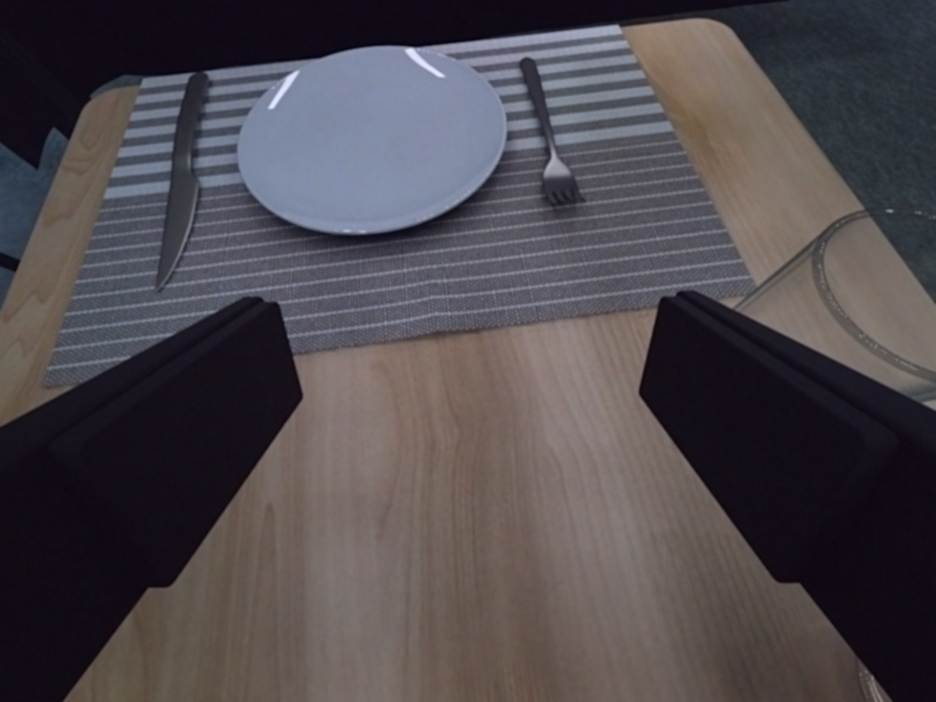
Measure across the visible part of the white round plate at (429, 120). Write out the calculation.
Physical size ≈ 20.2 cm
Opposite edges: (237, 163), (506, 118)
Size in pixels = sqrt((506 - 237)^2 + (163 - 118)^2) = 273 px
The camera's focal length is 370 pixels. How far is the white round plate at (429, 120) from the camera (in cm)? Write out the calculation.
Depth = focal length * physical size / size in pixels = 370 * 20.2 / 273 = 27.4 cm
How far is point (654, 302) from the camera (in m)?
0.23
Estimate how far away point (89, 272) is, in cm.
25.7
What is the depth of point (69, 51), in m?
0.94
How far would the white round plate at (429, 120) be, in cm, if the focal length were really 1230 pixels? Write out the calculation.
Depth = focal length * physical size / size in pixels = 1230 * 20.2 / 273 = 91.0 cm
